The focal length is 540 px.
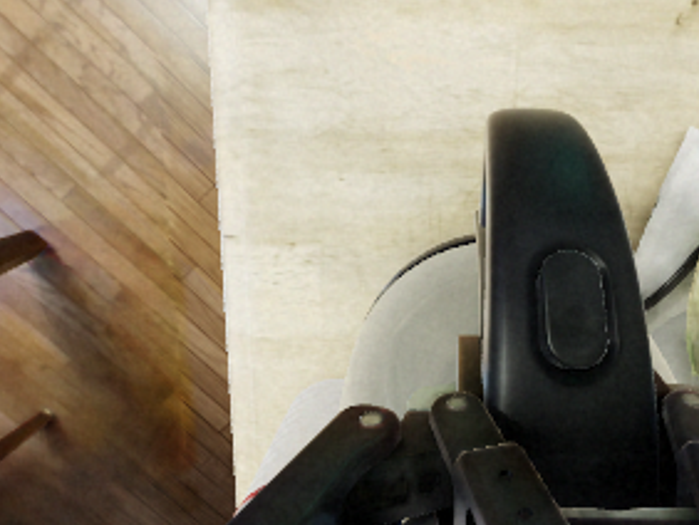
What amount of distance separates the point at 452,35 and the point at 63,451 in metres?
1.598

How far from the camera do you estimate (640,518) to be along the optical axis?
0.276 ft

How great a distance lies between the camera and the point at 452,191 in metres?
0.310

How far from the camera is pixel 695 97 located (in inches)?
10.45

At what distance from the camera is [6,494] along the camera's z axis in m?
1.650

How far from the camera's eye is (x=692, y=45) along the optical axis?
257mm

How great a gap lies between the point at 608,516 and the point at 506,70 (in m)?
0.254

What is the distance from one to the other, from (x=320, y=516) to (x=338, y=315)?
25.3 centimetres

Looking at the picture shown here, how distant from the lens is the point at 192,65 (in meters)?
1.236

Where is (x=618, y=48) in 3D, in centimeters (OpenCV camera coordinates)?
(15.5, -12.2, 26.7)

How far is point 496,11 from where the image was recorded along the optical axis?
275 mm

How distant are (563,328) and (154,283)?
4.503ft

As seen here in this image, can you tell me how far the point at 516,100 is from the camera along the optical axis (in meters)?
0.287

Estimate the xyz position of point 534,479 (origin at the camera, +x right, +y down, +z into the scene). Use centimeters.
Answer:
(3.2, 3.5, 8.6)
